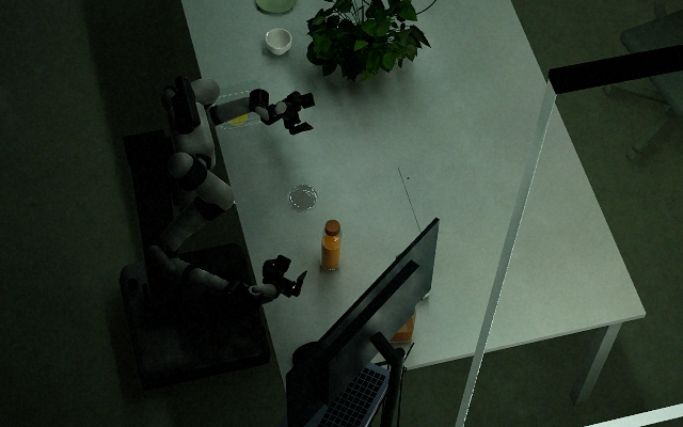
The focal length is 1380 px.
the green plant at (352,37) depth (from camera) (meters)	4.76
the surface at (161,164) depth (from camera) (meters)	4.26
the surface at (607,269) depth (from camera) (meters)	4.61
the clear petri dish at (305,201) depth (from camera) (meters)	4.68
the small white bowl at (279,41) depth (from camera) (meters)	5.06
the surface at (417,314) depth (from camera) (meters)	4.49
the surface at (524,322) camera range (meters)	4.49
